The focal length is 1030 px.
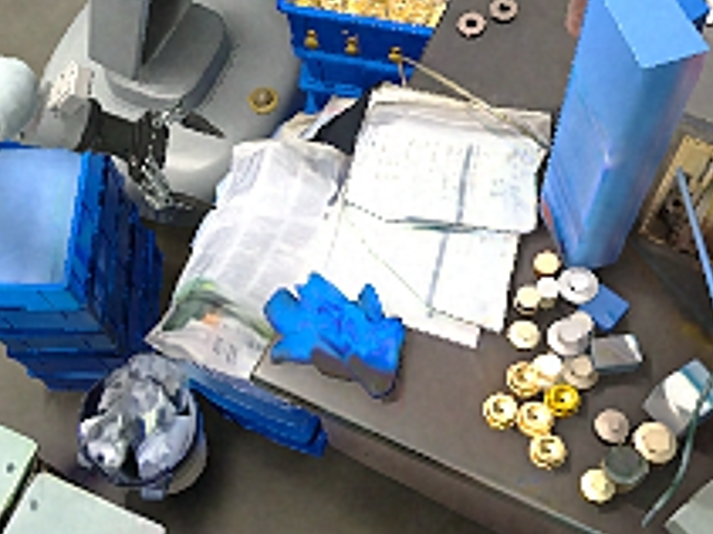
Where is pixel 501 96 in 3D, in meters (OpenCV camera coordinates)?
(0.202, -0.249, 1.516)

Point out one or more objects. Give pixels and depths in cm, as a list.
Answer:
- blue gauge column (599, 136): 111.2 cm

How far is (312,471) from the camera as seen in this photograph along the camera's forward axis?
2067 millimetres

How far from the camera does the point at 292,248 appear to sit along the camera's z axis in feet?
5.264

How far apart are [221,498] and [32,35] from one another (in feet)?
4.177

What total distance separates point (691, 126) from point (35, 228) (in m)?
1.070

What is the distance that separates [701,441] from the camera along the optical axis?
131.8 centimetres

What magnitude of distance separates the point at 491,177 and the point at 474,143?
5.9 cm

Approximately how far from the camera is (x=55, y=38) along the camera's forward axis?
2.509 metres

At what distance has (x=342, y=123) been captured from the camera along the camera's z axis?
1.665 m

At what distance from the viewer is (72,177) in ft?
5.921

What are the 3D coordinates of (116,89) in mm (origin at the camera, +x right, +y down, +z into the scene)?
(-504, -370, 2079)

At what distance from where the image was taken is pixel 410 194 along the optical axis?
56.99 inches

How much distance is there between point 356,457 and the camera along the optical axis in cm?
205.2
